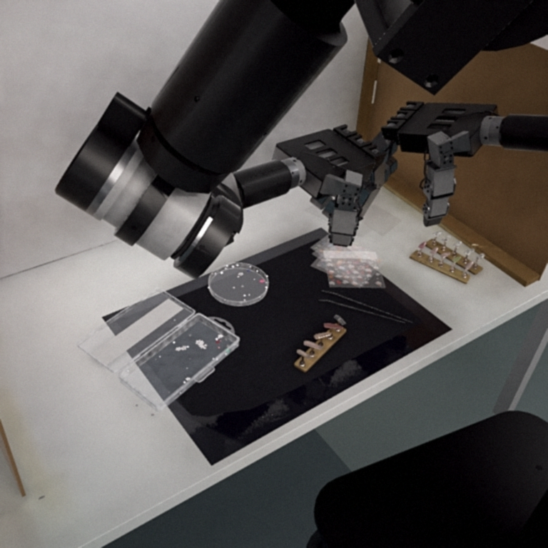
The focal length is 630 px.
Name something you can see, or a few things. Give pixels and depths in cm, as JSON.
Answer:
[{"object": "clear round dish", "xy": [232, 296], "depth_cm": 105.1}, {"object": "colorful sticker sheet", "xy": [320, 245], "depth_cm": 117.5}, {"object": "clear plastic box", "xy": [125, 344], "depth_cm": 94.1}, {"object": "wooden strip", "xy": [335, 330], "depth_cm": 100.0}]

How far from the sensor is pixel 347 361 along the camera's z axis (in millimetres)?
958

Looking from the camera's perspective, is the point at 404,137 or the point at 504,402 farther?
the point at 504,402

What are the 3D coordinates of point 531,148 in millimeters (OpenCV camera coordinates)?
(363, -177, 893)

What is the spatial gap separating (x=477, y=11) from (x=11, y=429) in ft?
2.530

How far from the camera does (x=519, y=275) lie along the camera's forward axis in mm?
1129

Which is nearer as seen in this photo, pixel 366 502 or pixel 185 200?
pixel 185 200

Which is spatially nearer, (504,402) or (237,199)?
(237,199)

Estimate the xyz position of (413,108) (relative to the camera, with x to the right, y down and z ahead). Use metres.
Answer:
(0.226, -0.269, 1.027)

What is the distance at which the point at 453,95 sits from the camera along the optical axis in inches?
45.69

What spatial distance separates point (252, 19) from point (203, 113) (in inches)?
2.79

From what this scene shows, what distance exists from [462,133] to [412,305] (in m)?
0.302

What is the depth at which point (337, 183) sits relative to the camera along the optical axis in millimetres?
867

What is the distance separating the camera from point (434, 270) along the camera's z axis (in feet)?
3.756

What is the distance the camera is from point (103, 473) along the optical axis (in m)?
0.787

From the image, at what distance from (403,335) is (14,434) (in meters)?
0.585

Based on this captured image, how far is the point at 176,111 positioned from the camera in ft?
1.425

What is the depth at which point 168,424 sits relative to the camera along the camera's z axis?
0.849 metres
